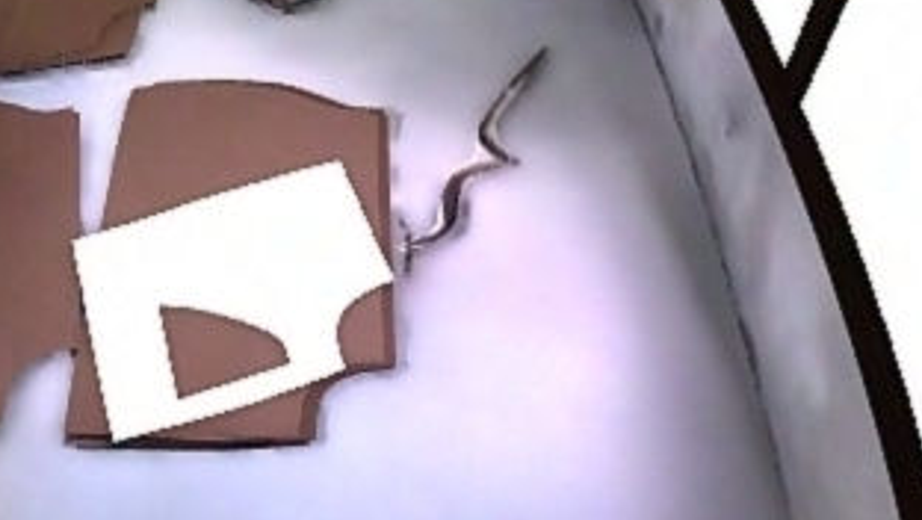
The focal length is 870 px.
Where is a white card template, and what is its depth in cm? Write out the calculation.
Location: (249, 261)
Endpoints: (92, 342), (380, 254)
Apparent span = sqrt((380 - 92)^2 + (342 - 254)^2) = 301 px
Actual span: about 37.1 cm
Depth = focal length * actual span / apparent span = 870 * 37.1 / 301 = 107.2 cm
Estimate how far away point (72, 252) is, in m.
1.09
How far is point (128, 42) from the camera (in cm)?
128.1
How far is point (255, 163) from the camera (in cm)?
116.0
